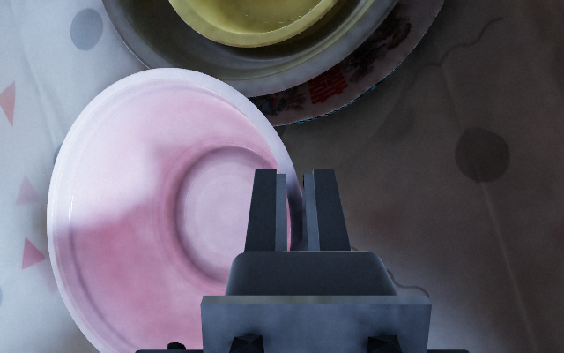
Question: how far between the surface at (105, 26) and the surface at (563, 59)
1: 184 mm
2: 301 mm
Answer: 2

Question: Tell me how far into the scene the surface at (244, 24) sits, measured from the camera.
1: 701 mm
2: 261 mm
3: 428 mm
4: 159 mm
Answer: 2

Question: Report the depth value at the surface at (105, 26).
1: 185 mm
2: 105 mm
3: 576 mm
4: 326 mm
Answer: 4

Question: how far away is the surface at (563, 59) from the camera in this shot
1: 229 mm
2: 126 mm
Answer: 1

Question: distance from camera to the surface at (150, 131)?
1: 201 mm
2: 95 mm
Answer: 1

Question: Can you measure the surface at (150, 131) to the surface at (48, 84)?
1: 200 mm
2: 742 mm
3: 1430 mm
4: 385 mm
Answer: 1

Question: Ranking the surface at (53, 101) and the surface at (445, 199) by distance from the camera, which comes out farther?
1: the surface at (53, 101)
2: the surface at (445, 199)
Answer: 1

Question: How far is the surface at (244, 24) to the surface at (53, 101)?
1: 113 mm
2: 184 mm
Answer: 2

